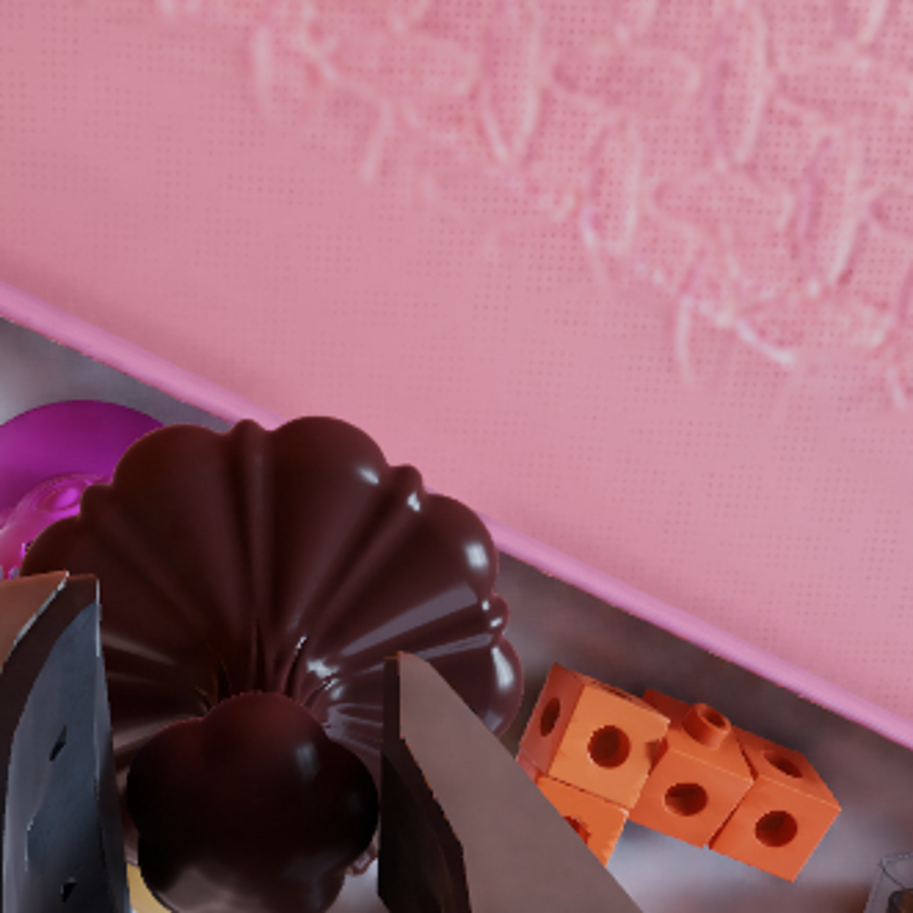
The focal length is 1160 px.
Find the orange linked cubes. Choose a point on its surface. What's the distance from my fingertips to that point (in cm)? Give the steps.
Where the fingertips would meet: pixel (257, 670), depth ≈ 12.8 cm
Orange linked cubes: pixel (707, 776), depth ≈ 23.2 cm
Forward = object depth − fingertip depth = 23.2 − 12.8 = 10.4 cm
Right of the fingertips ≈ 8.5 cm
Down from the fingertips ≈ 4.2 cm
Distance = √(forward² + right² + down²) = √(10.4² + 8.5² + 4.2²) = 14.1 cm
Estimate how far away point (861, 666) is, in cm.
25.4
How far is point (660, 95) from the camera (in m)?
0.227
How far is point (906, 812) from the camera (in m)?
0.260
